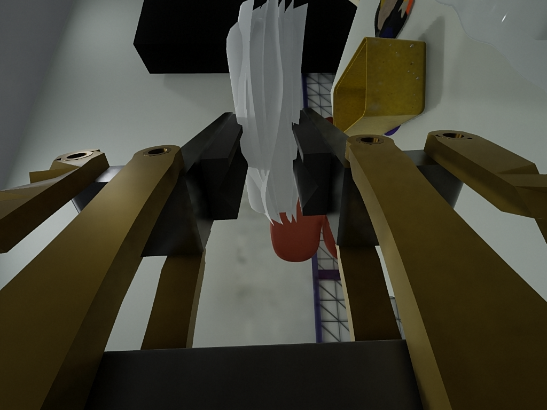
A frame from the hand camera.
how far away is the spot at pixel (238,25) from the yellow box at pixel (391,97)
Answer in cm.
38.3cm.
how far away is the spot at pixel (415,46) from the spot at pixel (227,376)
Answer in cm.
51.2cm.
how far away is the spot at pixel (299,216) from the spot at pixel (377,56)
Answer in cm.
59.4cm.
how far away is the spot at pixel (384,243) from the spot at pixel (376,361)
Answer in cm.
1.3cm.
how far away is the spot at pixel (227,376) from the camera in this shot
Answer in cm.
1.9cm.
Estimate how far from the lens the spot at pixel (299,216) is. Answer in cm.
90.2cm.
